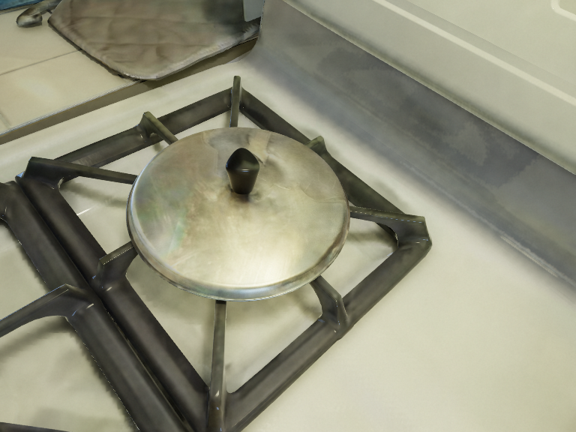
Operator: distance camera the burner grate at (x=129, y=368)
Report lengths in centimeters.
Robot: 24.4 cm.
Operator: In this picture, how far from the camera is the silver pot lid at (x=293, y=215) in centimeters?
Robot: 27.7 cm.
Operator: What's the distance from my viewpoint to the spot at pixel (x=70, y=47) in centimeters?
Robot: 42.9 cm.
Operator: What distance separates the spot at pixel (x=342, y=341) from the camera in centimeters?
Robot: 27.7 cm.
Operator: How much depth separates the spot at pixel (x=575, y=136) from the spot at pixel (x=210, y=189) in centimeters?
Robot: 5.2 cm.
